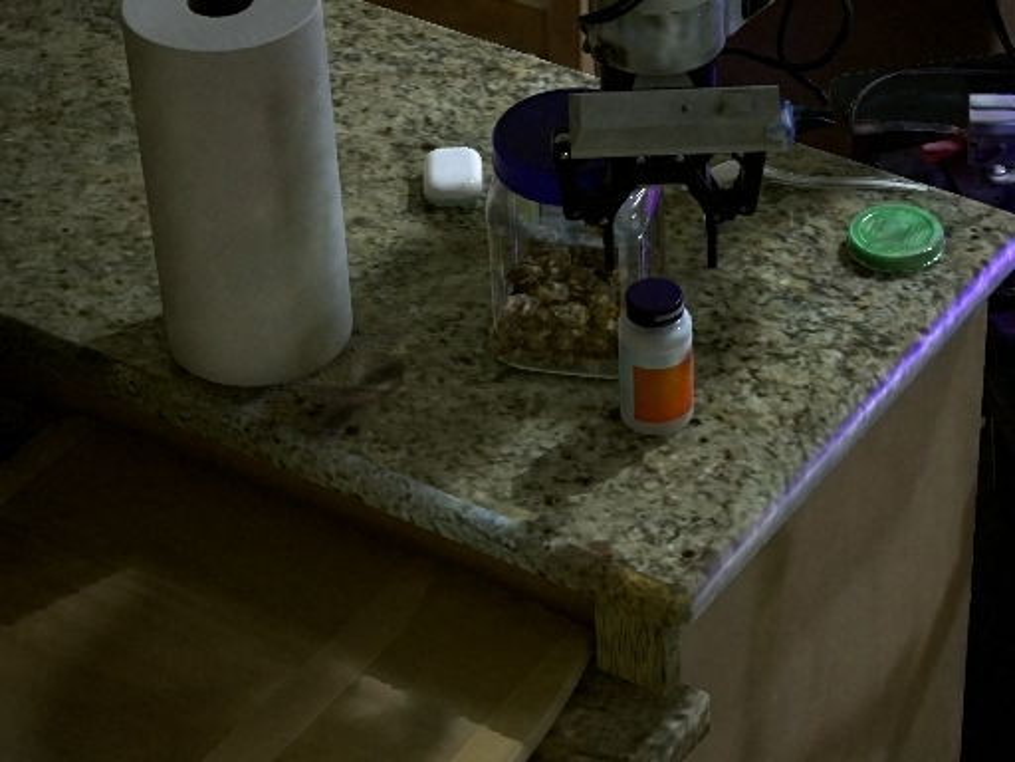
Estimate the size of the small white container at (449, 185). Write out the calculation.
Real size ≈ 4.4 cm
Edge pixels: (424, 176), (481, 176)
Size in the image = 481 - 424 = 57 px
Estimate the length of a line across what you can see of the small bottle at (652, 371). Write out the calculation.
Real size ≈ 5.0 cm
Edge pixels: (618, 373), (691, 370)
Size in the image = sqrt((691 - 618)^2 + (373 - 370)^2) = 73 px
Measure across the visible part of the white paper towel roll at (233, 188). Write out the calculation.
Real size ≈ 13.4 cm
Edge pixels: (147, 198), (338, 178)
Size in the image = sqrt((338 - 147)^2 + (198 - 178)^2) = 192 px
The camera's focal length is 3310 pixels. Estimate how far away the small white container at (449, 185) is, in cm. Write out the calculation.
Distance = focal length * real size / size in the image = 3310 * 4.4 / 57 = 255.5 cm
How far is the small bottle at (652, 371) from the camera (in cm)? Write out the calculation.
Distance = focal length * real size / size in the image = 3310 * 5.0 / 73 = 226.7 cm
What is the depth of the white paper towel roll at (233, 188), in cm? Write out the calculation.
Distance = focal length * real size / size in the image = 3310 * 13.4 / 192 = 231.0 cm
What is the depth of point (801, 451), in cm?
227.5
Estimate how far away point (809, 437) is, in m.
2.286
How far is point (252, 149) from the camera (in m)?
2.234
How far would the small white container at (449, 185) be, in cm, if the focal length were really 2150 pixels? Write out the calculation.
Distance = focal length * real size / size in the image = 2150 * 4.4 / 57 = 166.0 cm
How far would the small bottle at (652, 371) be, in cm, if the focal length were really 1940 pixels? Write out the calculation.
Distance = focal length * real size / size in the image = 1940 * 5.0 / 73 = 132.9 cm
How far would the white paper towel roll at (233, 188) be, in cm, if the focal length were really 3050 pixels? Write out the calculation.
Distance = focal length * real size / size in the image = 3050 * 13.4 / 192 = 212.9 cm
